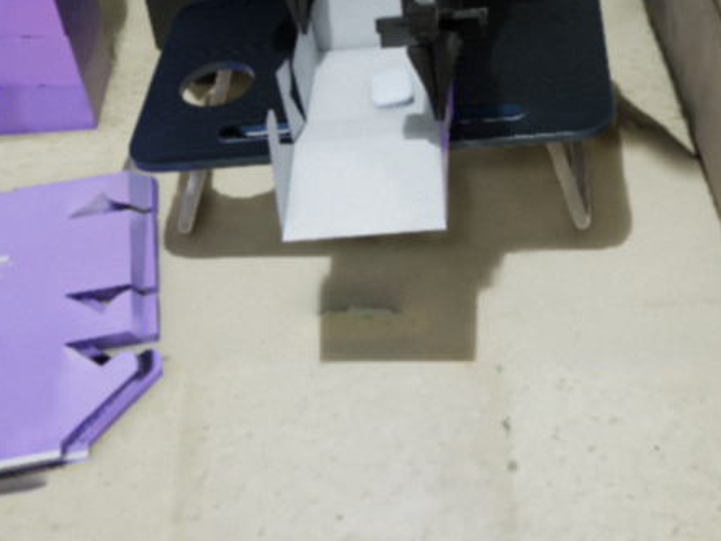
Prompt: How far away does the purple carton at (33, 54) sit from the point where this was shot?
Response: 1.56 m.

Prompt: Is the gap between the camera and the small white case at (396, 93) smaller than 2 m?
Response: Yes.

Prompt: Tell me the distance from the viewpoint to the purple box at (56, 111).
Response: 1.62 m.

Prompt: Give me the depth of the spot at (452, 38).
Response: 1.07 m.

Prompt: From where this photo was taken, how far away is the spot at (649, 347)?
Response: 1.28 m.

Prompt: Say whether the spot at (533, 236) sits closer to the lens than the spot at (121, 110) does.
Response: Yes.

